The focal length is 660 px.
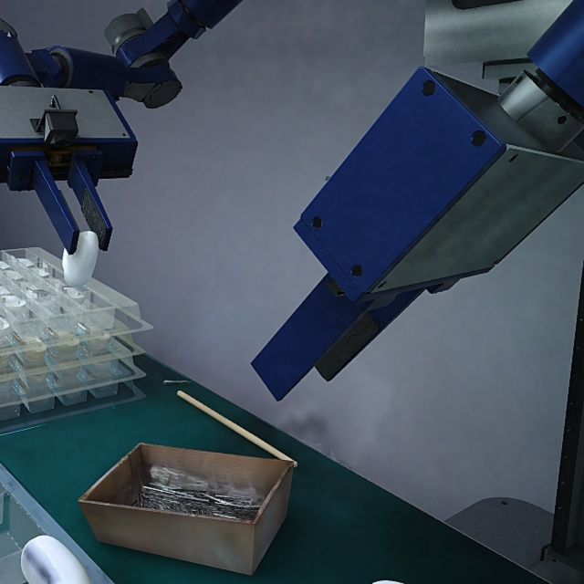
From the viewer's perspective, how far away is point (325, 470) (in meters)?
0.523

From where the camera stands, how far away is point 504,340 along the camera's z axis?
1.248 meters

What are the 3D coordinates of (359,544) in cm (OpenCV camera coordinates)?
(4.5, 16.5, 43.1)

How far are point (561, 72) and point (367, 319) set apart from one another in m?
0.165

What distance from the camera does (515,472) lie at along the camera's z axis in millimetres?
1274

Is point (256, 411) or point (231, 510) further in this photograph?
point (256, 411)

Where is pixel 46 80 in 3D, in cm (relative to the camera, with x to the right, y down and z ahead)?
(-28.5, -24.5, 76.4)

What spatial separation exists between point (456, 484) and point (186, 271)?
113.4 centimetres

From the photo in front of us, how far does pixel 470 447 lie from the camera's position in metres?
1.350

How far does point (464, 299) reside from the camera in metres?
1.305

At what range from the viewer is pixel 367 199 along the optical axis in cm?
25.4

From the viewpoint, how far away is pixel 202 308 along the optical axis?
211.3 centimetres

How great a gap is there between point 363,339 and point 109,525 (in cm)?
20.4

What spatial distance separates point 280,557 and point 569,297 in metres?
0.879

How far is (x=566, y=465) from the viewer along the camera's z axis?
920 millimetres

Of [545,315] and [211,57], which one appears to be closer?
[545,315]

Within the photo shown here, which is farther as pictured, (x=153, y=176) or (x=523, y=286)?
(x=153, y=176)
